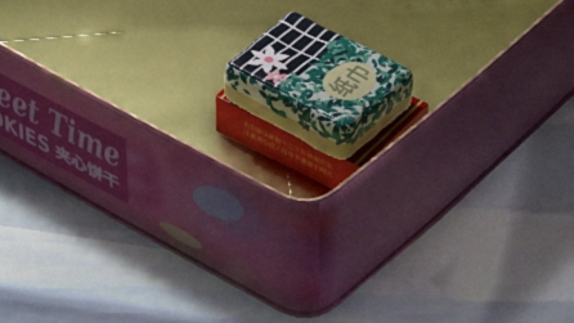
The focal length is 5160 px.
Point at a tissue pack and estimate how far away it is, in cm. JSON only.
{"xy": [274, 76], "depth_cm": 239.4}
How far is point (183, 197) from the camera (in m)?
2.356
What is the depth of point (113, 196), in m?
2.393
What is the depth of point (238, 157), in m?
2.427
